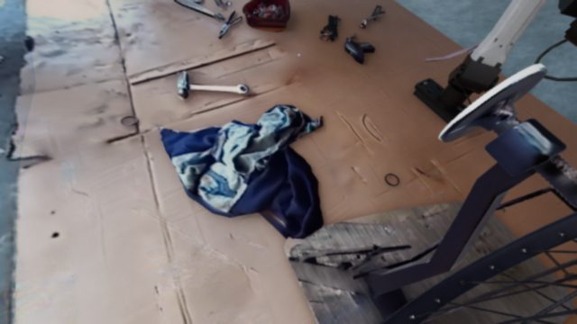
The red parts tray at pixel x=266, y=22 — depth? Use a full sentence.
The image puts the red parts tray at pixel x=266, y=22 at a depth of 835 mm.
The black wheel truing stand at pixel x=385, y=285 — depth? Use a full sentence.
The image puts the black wheel truing stand at pixel x=385, y=285 at a depth of 379 mm.
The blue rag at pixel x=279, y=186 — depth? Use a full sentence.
The image puts the blue rag at pixel x=279, y=186 at a depth of 497 mm.
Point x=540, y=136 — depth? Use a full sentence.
The image puts point x=540, y=136 at a depth of 152 mm.
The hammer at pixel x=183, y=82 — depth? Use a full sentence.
The image puts the hammer at pixel x=183, y=82 at a depth of 660 mm.
